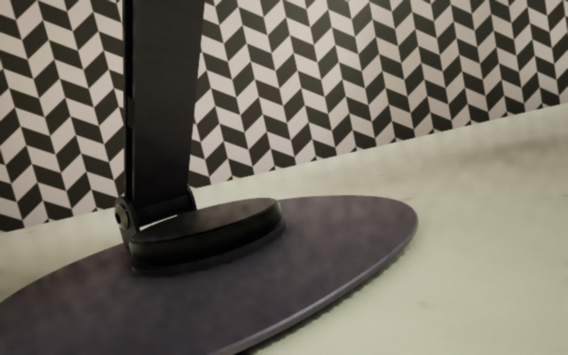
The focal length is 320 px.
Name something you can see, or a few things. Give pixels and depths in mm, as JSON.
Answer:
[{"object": "dark phone stand", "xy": [155, 287], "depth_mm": 53}]

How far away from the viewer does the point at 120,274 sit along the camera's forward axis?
2.57 inches

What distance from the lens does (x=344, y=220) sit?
6.8cm

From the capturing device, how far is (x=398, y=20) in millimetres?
382

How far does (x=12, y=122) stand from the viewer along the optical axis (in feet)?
1.103

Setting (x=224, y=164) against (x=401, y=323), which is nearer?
(x=401, y=323)

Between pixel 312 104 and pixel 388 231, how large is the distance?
0.335m

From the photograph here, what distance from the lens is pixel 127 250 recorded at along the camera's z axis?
0.283 feet

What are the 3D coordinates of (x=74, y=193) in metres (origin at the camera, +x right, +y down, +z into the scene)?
(-0.227, 0.017, 0.349)

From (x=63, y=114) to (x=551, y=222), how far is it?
40.9 cm

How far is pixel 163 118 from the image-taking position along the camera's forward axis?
7.5cm

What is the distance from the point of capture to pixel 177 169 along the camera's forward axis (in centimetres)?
8.4

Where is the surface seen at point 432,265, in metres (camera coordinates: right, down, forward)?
(0.020, 0.012, 0.044)

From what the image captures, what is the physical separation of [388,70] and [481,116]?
134mm

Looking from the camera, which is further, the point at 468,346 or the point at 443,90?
the point at 443,90

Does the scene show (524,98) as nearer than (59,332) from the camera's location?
No

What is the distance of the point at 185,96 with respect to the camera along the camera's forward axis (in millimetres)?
76
